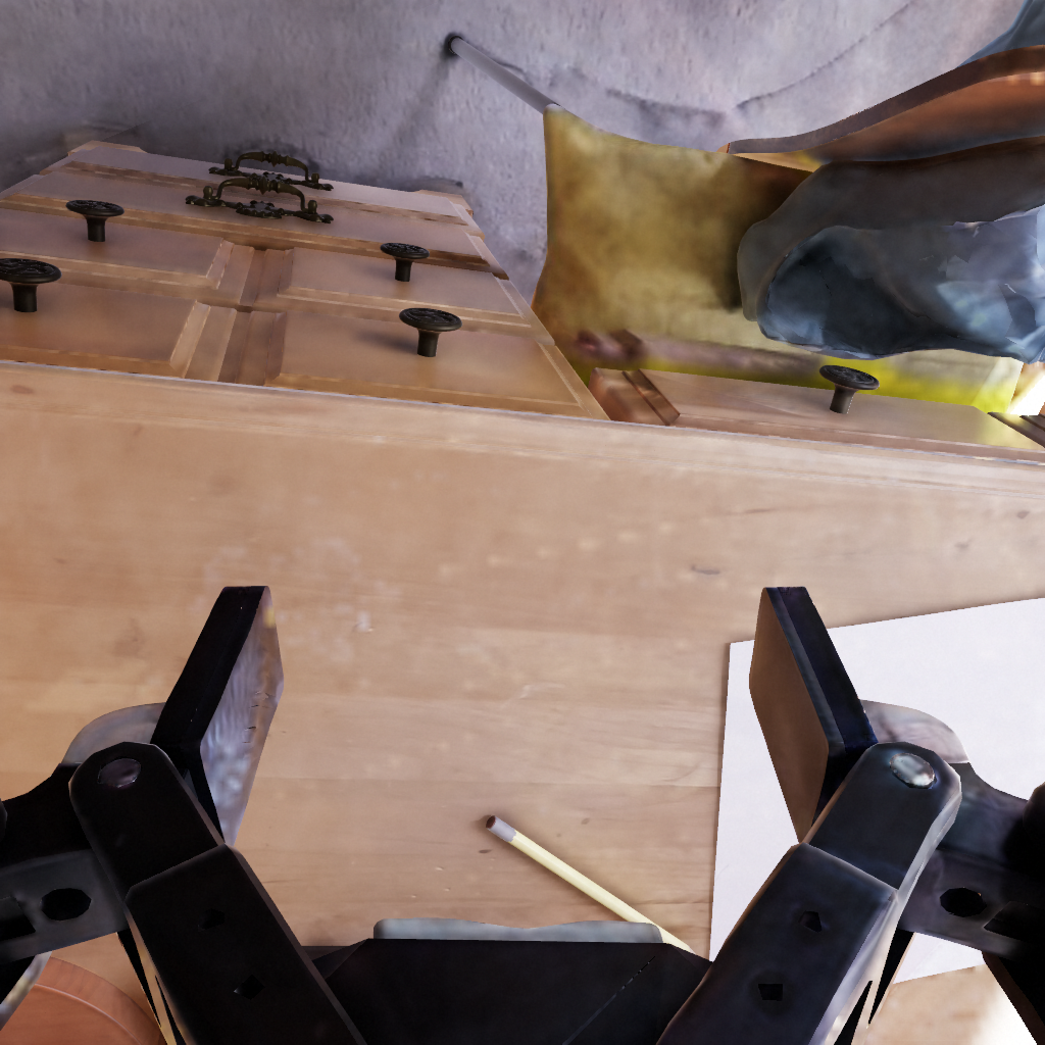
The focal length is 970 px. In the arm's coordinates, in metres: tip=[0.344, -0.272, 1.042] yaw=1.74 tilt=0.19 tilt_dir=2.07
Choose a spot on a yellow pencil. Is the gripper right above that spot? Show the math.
Yellow pencil: at (591, 886)
Spot straight below the gripper: (353, 116)
Gap right in the image ≈ 0.078 m
Gap up in the image ≈ -0.318 m
Image right, in the arm's axes = (cos(yaw), sin(yaw)) = (cos(1.74), sin(1.74)) = (-0.168, 0.986)
Image up, in the arm's axes = (-sin(yaw), cos(yaw)) = (-0.986, -0.168)
Move = gap right · image right + gap up · image up = 0.078 · (-0.168, 0.986) + (-0.318) · (-0.986, -0.168) = (0.300, 0.130) m
Goal = tip + move = (0.344, -0.272) + (0.300, 0.130) = (0.644, -0.142) m
Length of the move = √(0.300² + 0.130²) = 0.327 m
Lined up (within 0.02 m)? 0.327 ≥ 0.02, so no
